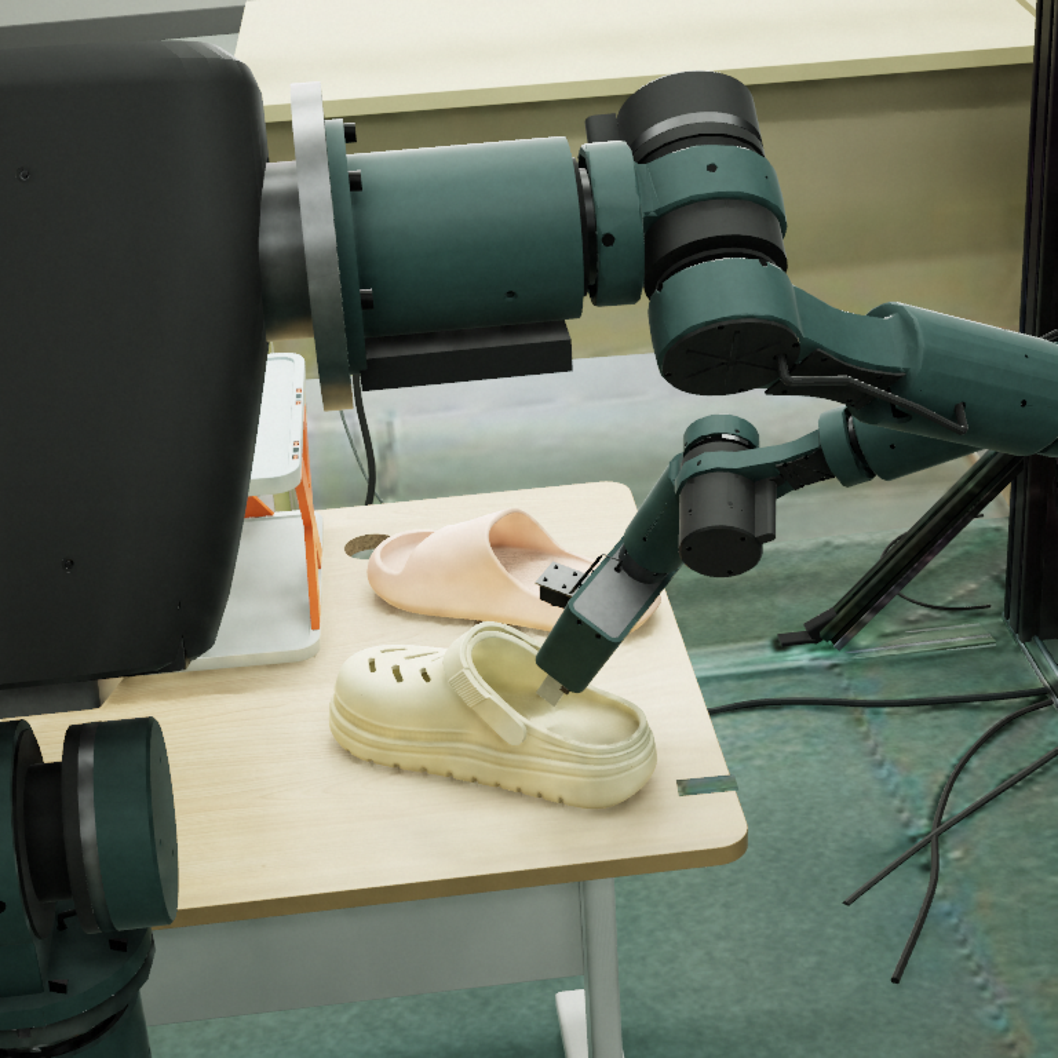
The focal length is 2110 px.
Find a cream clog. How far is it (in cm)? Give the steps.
Location: (577, 741)
Edges: (339, 672), (654, 740)
Apparent span = sqrt((654 - 339)^2 + (740 - 672)^2) = 322 px
Actual span ≈ 25.2 cm
Depth = focal length * actual span / apparent span = 2110 * 25.2 / 322 = 165.1 cm
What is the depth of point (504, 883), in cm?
150.6
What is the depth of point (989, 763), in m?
2.69
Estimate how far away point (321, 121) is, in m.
1.01
